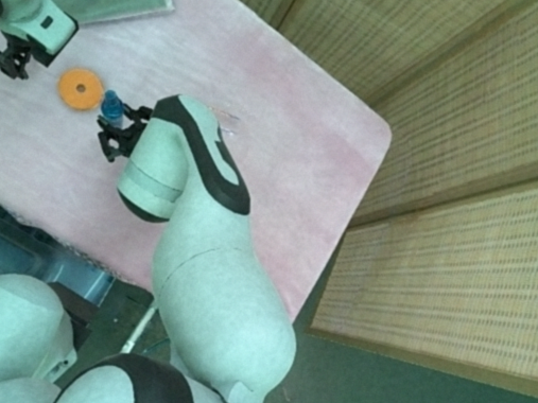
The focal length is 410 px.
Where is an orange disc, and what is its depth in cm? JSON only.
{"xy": [94, 91], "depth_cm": 87.8}
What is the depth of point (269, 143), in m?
1.01
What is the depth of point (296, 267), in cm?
100.4
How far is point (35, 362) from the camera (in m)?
0.49
